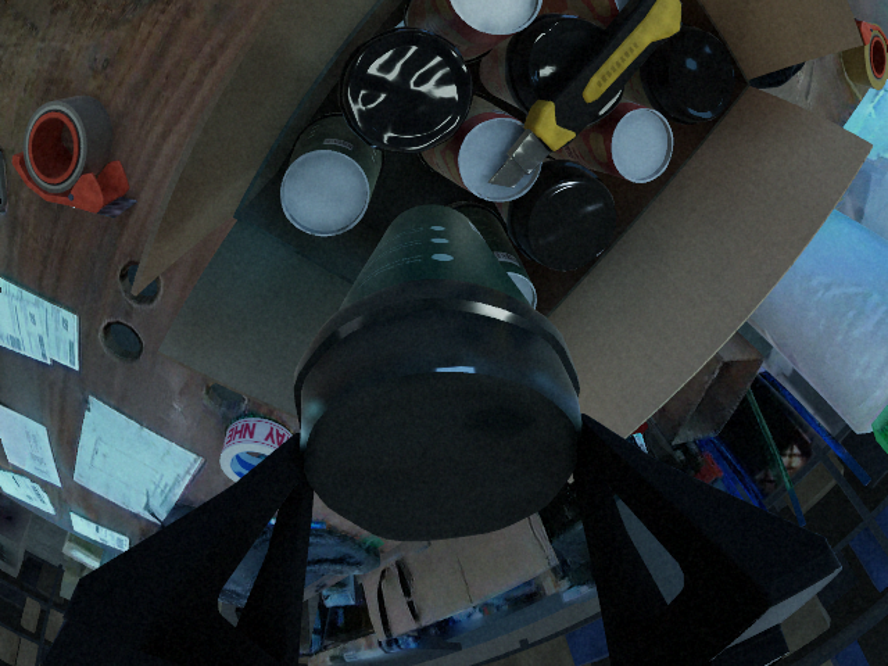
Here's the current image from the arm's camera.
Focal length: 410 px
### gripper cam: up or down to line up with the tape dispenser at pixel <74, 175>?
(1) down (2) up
2

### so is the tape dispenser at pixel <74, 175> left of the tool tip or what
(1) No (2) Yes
2

